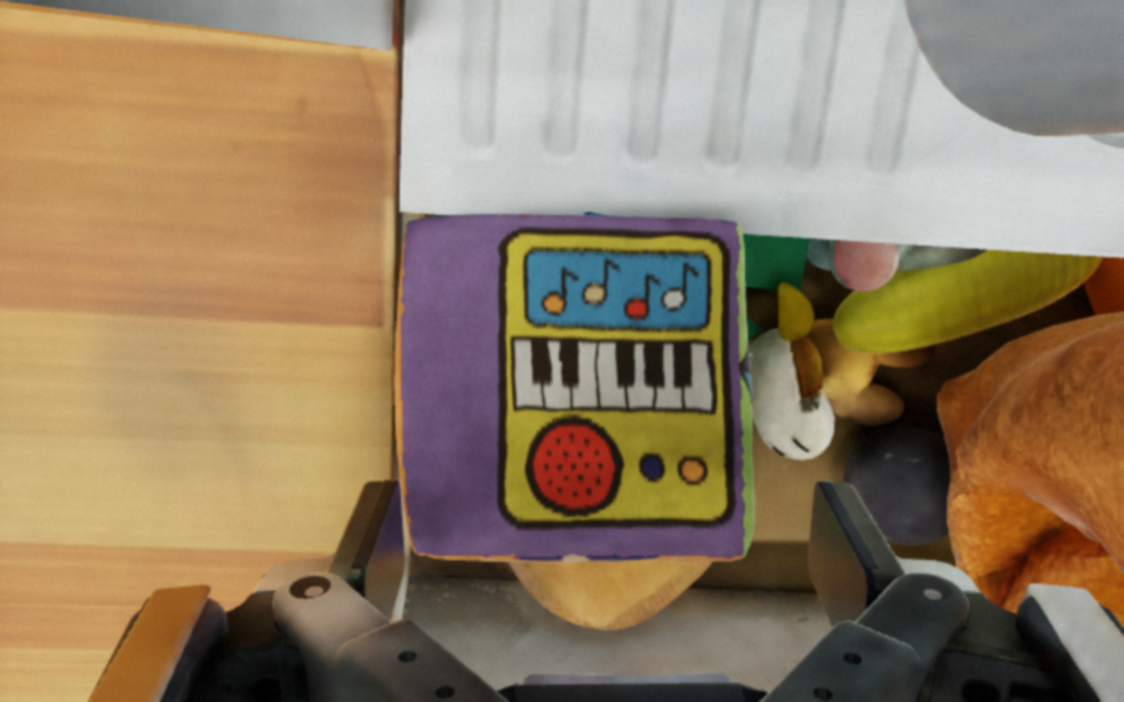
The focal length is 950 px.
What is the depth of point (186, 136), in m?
0.204
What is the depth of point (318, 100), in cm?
20.3
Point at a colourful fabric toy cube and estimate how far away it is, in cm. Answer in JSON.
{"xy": [597, 433], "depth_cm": 20.5}
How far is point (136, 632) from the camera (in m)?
0.139
